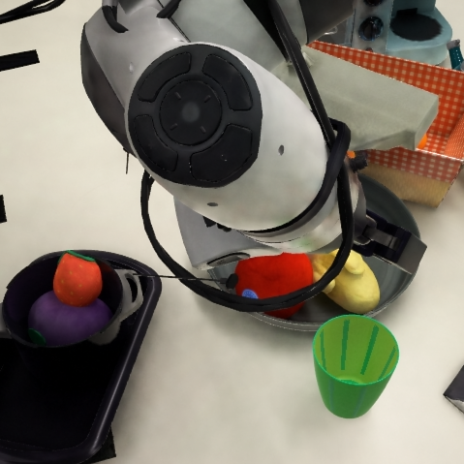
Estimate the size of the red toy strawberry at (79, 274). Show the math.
True span ≈ 5.0 cm
Endpoints: (69, 305), (86, 256)
Span in the image = √((86 − 69)² + (305 − 256)²) = 52 px
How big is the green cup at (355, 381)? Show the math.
True span ≈ 9.8 cm
Endpoints: (355, 315), (355, 418)
Span in the image = 418 − 315 = 103 px
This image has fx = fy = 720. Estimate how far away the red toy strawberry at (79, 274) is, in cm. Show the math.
Distance from the camera = focal length × true span ÷ span in the image = 720 × 5.0 ÷ 52 = 69.2 cm
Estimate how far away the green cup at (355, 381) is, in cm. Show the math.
Distance from the camera = focal length × true span ÷ span in the image = 720 × 9.8 ÷ 103 = 68.5 cm
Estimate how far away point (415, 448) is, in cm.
66.8
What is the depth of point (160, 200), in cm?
89.8
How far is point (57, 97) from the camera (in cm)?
104.7
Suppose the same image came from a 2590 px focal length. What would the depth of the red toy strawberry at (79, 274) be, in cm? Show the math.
Distance from the camera = focal length × true span ÷ span in the image = 2590 × 5.0 ÷ 52 = 249.0 cm
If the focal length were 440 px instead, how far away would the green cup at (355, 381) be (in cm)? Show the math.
Distance from the camera = focal length × true span ÷ span in the image = 440 × 9.8 ÷ 103 = 41.9 cm
